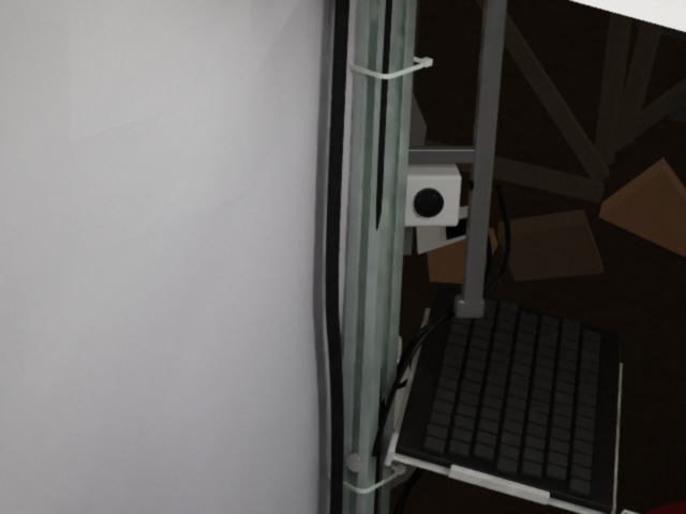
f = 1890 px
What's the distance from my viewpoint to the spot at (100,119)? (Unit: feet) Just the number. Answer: 3.8
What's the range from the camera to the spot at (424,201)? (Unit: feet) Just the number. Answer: 4.5
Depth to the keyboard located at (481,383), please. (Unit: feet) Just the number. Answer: 5.0
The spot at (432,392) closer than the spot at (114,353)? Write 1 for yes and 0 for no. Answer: 0
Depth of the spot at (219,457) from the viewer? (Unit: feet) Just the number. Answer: 4.4
